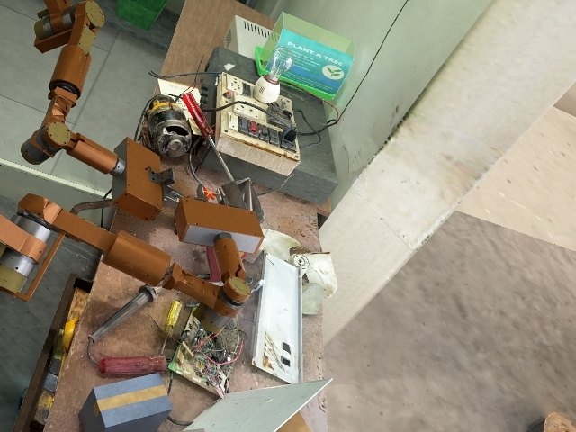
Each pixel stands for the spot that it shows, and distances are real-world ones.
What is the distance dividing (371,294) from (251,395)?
36.85 inches

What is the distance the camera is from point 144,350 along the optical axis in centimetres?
103.2

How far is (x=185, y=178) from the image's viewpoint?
1394mm

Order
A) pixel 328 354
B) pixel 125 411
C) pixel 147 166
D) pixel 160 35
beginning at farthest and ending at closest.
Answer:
pixel 160 35, pixel 328 354, pixel 147 166, pixel 125 411

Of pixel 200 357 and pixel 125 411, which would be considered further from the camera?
pixel 200 357

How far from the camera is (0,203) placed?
209.0 cm

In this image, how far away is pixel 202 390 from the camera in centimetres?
103.4

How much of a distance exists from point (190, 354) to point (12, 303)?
1071mm

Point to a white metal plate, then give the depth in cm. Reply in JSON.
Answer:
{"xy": [274, 301], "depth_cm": 121.7}

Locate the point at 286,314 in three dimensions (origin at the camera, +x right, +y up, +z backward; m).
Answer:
(-0.003, -0.201, -1.218)

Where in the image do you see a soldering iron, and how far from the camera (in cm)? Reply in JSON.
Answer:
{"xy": [131, 306], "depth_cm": 105.1}

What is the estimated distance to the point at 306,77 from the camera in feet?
5.69

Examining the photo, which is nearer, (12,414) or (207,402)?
(207,402)

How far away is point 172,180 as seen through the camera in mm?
1169

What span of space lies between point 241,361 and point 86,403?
32.0 cm

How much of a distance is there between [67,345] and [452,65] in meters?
0.99

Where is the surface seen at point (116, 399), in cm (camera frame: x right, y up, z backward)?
(-24.6, -26.3, -85.6)

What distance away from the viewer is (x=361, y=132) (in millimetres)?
1618

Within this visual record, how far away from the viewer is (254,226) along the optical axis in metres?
1.15
